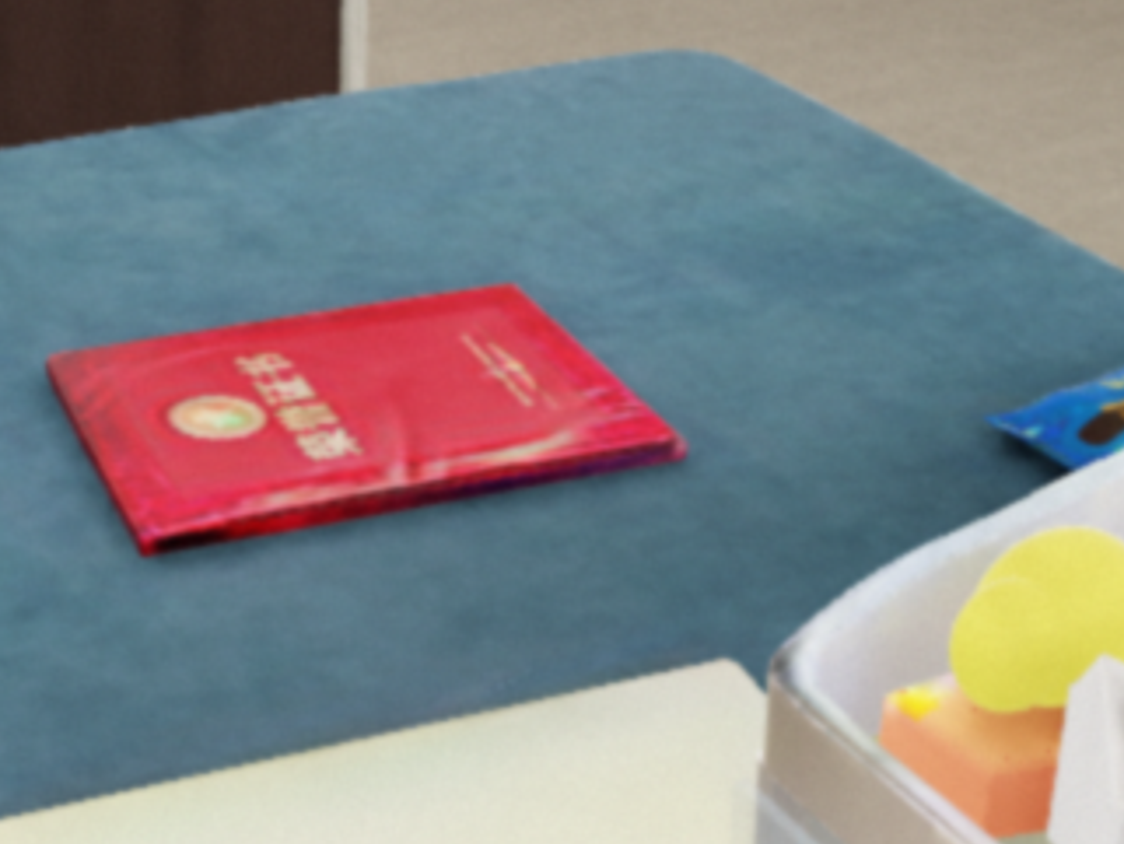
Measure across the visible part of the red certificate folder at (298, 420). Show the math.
Real size ~ 21.7 cm
Opposite edges: (88, 457), (601, 367)
Size in the image = sqrt((601 - 88)**2 + (457 - 367)**2) = 521 px
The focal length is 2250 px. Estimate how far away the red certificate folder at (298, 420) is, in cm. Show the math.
Depth = focal length * real size / size in the image = 2250 * 21.7 / 521 = 93.7 cm
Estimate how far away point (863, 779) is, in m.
0.381
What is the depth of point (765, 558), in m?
0.813
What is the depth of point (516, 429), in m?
0.878
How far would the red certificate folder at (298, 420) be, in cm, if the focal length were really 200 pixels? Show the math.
Depth = focal length * real size / size in the image = 200 * 21.7 / 521 = 8.3 cm
